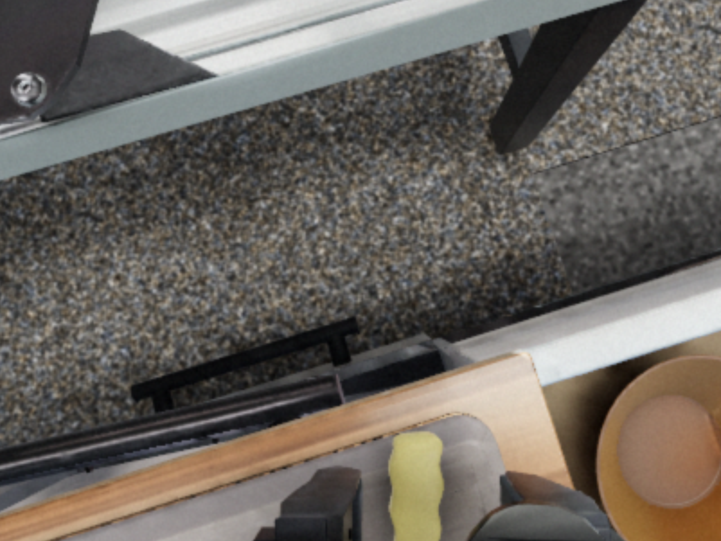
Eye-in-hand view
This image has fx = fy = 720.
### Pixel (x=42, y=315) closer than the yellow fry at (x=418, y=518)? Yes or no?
No.

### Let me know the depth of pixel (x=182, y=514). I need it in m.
0.219

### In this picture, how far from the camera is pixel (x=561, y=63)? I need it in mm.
471

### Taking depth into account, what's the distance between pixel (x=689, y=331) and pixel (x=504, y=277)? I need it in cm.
52.3

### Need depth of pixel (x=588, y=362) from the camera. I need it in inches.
9.1

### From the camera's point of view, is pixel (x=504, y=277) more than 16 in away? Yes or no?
Yes.

